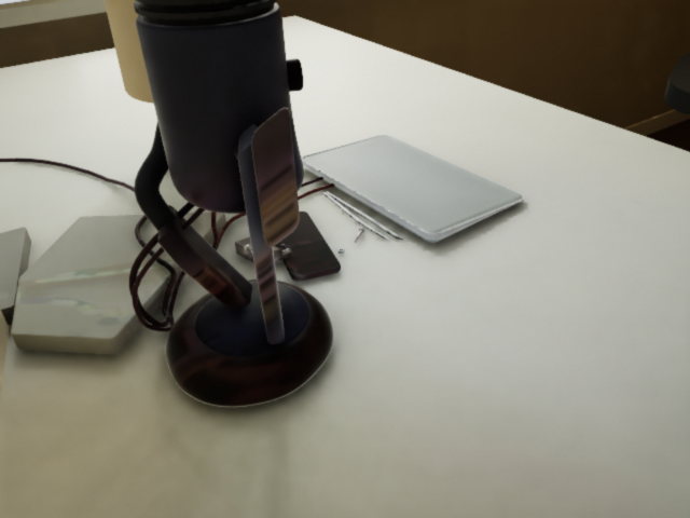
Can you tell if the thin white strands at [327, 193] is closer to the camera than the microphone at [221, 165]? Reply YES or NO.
NO
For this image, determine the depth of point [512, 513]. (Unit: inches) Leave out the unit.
11.9
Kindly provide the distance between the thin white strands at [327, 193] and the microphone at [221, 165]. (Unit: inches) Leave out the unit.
11.3
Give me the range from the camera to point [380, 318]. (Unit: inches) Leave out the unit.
17.0
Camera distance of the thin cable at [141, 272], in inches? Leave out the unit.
14.4
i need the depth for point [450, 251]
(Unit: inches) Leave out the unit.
19.7
